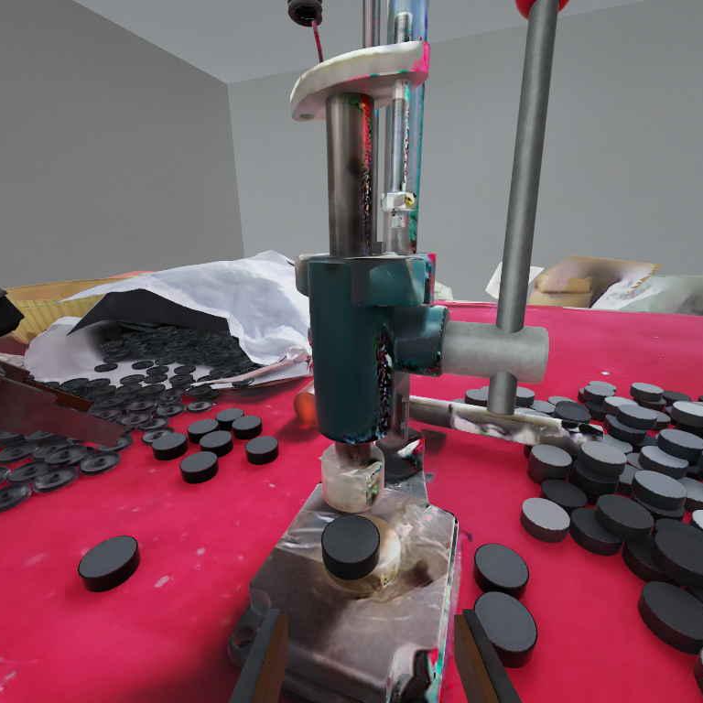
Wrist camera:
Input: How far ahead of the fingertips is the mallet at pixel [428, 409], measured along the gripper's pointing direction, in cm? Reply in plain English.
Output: Still 28.2 centimetres.
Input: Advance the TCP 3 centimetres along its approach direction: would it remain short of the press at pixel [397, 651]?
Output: Yep
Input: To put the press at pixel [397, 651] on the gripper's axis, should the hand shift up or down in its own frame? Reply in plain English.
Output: You'd move down.
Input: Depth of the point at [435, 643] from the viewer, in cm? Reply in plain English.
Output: Close to 17.5 centimetres.
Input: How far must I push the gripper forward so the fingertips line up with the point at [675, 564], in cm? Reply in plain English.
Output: Roughly 10.8 centimetres ahead of the tips.
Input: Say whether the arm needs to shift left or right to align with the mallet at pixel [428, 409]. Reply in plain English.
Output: Confirmed: right.
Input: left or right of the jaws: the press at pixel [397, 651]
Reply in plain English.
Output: For the press at pixel [397, 651], it's right.
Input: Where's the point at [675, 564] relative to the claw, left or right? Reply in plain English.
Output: Right, I think.
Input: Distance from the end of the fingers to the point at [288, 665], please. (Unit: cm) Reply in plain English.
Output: 10.5 centimetres, roughly.
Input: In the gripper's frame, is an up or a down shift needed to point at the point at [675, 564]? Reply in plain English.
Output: The gripper should go down.
